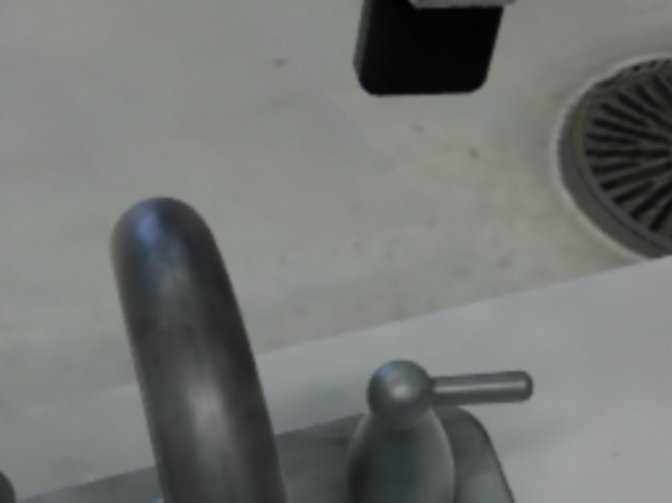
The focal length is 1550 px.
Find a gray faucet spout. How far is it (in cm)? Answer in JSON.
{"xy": [206, 393], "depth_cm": 25.3}
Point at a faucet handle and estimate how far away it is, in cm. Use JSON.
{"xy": [412, 470], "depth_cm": 38.1}
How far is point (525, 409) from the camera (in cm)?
44.7
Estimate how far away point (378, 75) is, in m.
0.254
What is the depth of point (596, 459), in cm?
43.5
